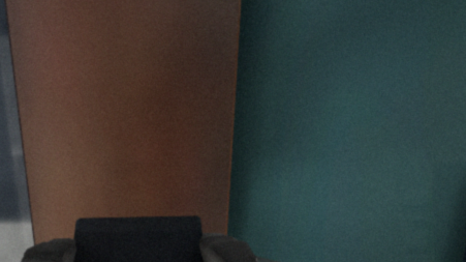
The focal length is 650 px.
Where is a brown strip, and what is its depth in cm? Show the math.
Pixel: (79, 41)
Opposite edges: (13, 78), (236, 74)
Span in the image = √((236 - 13)² + (78 - 74)²) = 223 px
Real span ≈ 4.7 cm
Distance from the camera = focal length · real span / span in the image = 650 · 4.7 / 223 = 13.7 cm
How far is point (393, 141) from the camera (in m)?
0.158
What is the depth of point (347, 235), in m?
0.172
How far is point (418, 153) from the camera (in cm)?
16.0
